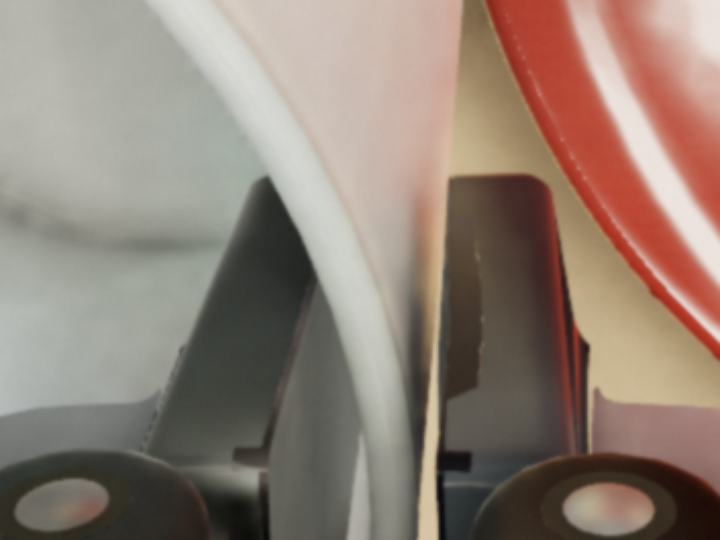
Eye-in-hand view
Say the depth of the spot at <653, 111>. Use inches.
About 9.2 in

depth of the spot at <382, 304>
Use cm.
About 8.9 cm

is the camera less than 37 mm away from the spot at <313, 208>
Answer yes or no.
No

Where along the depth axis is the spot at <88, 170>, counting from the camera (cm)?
About 21.5 cm

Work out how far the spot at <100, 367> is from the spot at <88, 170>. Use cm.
About 3.3 cm

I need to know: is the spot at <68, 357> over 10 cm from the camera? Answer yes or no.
Yes

